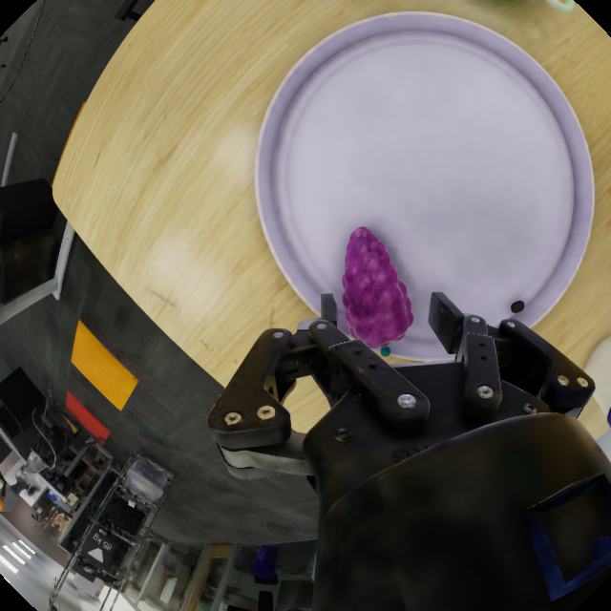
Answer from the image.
Which is closer to the end-of-arm tool, the point at <461, 255> or the point at <508, 290>? the point at <461, 255>
Determine the left-right offset of the point at <576, 286> from the fingertips. right by 188 millimeters
What is the remaining forward travel for the fingers to reach the point at <576, 286>? about 11 millimeters
